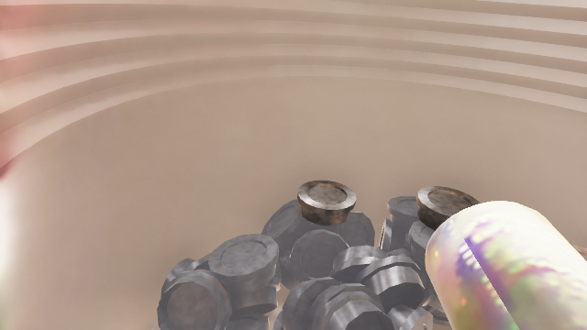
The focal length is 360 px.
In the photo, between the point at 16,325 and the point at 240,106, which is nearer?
the point at 16,325

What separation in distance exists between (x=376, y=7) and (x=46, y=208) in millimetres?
126

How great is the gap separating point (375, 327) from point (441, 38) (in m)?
0.109

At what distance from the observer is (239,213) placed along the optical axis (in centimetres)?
15.8

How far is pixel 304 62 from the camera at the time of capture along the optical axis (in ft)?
0.469

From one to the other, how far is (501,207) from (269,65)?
0.094 m

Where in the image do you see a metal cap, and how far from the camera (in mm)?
(338, 198), 146 mm

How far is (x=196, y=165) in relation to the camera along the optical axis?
13.2 cm

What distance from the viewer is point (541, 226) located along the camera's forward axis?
72mm

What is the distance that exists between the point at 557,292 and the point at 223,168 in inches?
4.38

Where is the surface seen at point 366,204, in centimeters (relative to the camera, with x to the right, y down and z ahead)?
(3.6, 2.0, 17.8)

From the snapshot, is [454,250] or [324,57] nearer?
[454,250]

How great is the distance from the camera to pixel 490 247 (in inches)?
2.73

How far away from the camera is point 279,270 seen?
0.446 ft

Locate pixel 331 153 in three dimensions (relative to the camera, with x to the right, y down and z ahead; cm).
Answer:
(1.7, -0.5, 16.5)

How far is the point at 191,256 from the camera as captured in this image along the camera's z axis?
0.145 m

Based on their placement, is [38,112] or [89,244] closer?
[38,112]

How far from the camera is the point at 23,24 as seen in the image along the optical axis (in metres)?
0.065
